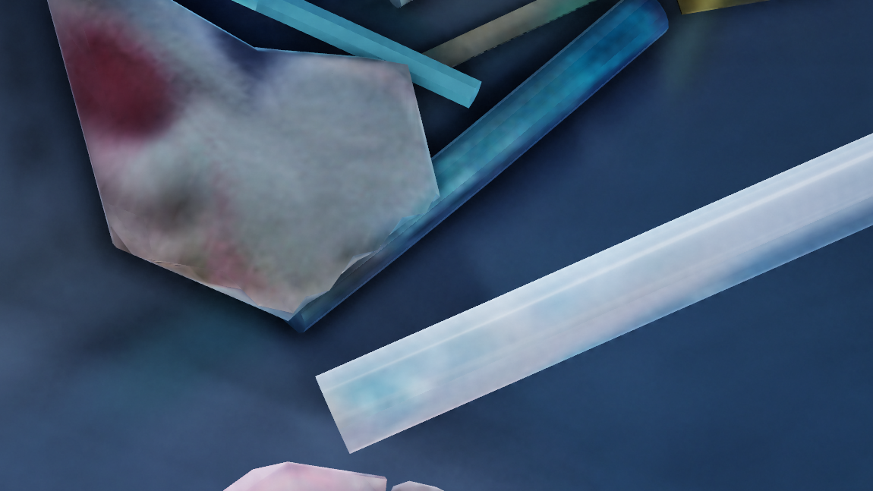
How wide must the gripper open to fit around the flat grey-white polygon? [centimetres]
Looks like 5.7 centimeters.
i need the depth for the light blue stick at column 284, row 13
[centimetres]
Approximately 56.6 centimeters.
